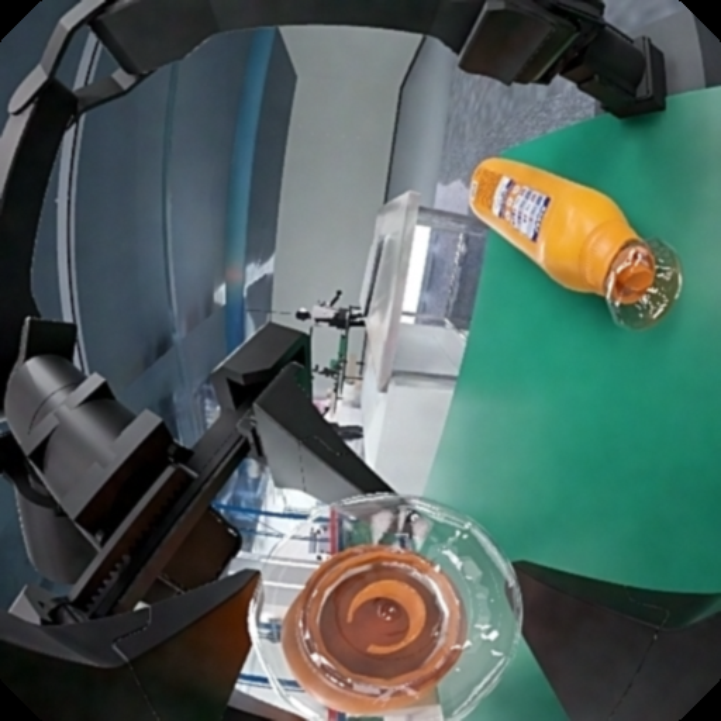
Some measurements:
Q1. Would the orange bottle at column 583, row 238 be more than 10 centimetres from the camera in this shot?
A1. yes

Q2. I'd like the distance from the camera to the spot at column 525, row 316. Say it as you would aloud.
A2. thirty-six centimetres

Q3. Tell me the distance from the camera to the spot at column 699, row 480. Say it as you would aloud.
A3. eleven centimetres

